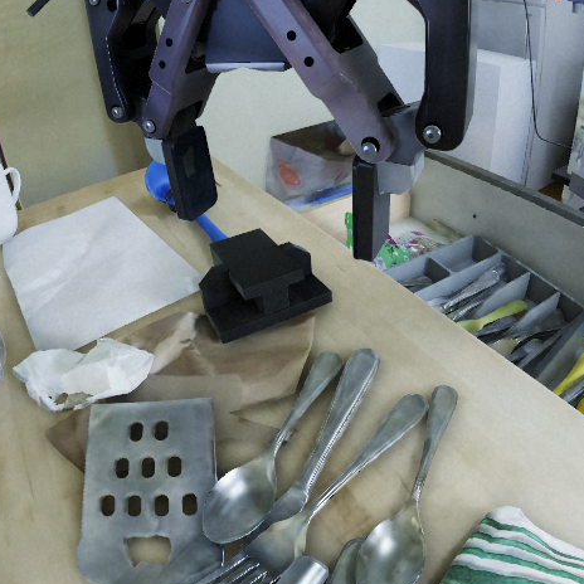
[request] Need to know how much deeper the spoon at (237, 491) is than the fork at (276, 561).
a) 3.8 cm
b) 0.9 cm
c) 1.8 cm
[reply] a)
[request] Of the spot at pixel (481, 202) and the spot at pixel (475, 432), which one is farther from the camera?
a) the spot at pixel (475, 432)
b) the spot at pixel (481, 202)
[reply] b)
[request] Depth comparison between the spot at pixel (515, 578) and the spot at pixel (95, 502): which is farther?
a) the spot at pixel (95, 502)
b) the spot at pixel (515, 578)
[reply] a)
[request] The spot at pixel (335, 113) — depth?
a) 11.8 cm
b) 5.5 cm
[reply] a)
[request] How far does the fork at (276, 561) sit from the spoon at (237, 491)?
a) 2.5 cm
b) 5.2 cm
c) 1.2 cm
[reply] b)
